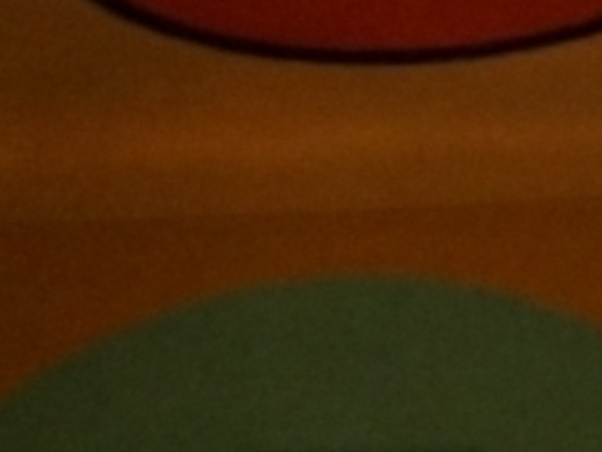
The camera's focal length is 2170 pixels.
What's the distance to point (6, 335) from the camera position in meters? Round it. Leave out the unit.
0.13
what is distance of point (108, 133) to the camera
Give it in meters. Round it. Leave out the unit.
0.13
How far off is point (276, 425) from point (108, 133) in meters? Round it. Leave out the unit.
0.02
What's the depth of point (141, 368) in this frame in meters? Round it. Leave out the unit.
0.13
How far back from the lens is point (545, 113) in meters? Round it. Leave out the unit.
0.13
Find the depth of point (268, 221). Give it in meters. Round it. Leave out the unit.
0.13
